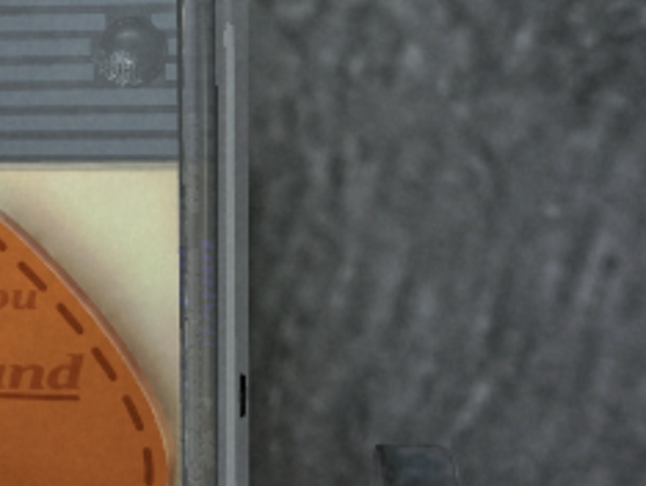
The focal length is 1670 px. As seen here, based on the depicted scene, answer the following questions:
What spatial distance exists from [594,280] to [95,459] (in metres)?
0.067

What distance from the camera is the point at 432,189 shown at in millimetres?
212

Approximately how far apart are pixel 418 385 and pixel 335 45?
0.145ft

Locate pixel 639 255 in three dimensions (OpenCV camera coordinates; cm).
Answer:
(3.9, 0.2, 21.0)

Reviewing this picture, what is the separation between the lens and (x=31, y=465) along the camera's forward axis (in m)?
0.192

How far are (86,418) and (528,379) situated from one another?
2.28 inches

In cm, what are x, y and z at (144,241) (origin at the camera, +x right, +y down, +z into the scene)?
(-2.0, 0.0, 19.2)

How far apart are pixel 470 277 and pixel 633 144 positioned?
0.026 metres

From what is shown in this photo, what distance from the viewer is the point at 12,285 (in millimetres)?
190

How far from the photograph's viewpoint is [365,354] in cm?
21.4

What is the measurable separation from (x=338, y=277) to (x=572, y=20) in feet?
0.141

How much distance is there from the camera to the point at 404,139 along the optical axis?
21.2cm

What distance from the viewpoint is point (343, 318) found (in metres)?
0.215

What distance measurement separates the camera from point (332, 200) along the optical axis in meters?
0.214

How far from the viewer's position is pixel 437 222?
0.699 ft

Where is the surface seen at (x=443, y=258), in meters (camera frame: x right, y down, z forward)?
(0.015, 0.002, 0.213)

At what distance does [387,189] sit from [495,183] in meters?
0.013

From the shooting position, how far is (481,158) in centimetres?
21.0
